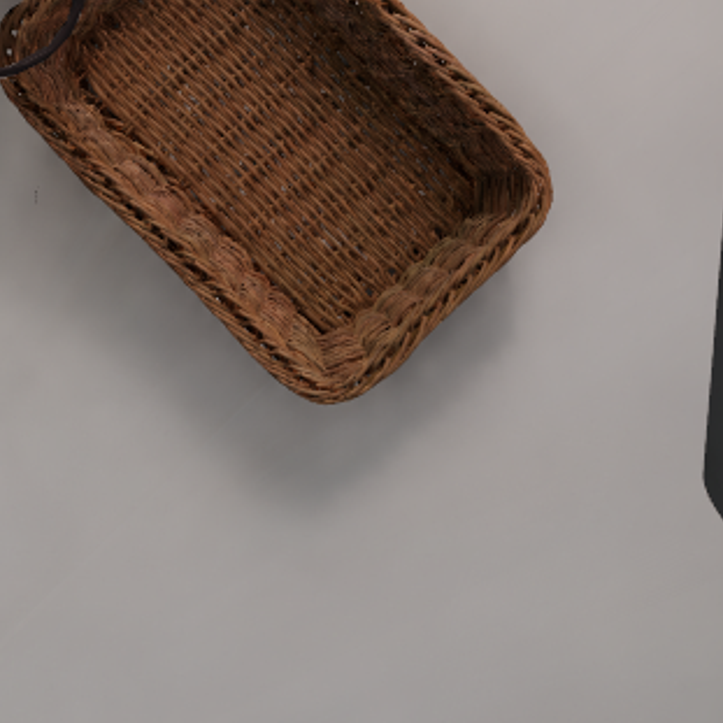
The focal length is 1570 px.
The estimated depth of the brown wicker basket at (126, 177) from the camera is 91cm.
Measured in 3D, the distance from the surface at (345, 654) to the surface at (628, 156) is 35cm.
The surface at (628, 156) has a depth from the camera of 97cm.
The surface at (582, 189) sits 97cm from the camera.
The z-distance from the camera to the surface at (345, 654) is 98cm.
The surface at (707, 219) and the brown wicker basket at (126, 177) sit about 36cm from each other.
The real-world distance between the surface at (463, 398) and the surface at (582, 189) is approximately 15cm.
